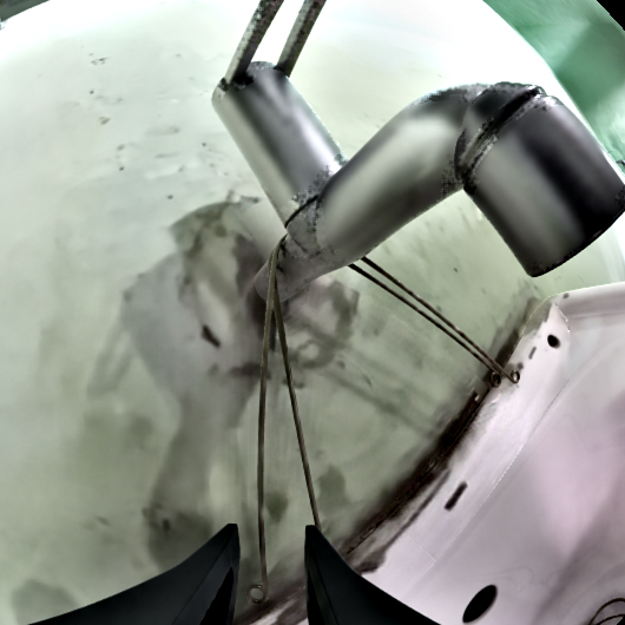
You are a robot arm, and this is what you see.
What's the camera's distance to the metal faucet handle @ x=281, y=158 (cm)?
6.5 centimeters
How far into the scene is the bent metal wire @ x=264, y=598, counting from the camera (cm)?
6.8 centimeters
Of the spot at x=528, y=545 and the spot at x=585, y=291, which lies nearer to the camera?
the spot at x=528, y=545
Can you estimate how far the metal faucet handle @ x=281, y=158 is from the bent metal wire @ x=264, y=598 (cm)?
12.8 centimeters
